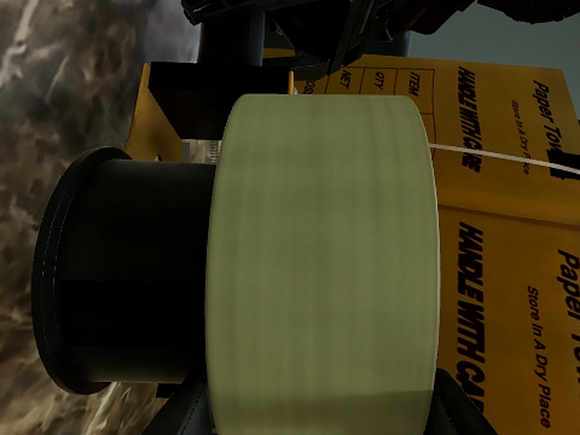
Q1. I'd like to know the distance between the spot at pixel (256, 23) and the pale yellow tape roll at (361, 330). Give it in cm.
A1. Approx. 17.3cm

Q2. I'd like to know the distance between the spot at pixel (489, 162) and the spot at pixel (213, 83). Give it in cm.
A2. Approx. 87.8cm

Q3. I'd like to know the distance between the spot at pixel (413, 255) and the spot at pixel (314, 96). Give it in cm.
A3. Approx. 5.7cm

Q4. I'd like to know the distance between the spot at pixel (85, 329) and the spot at pixel (75, 236). Give it in cm.
A4. Approx. 2.5cm

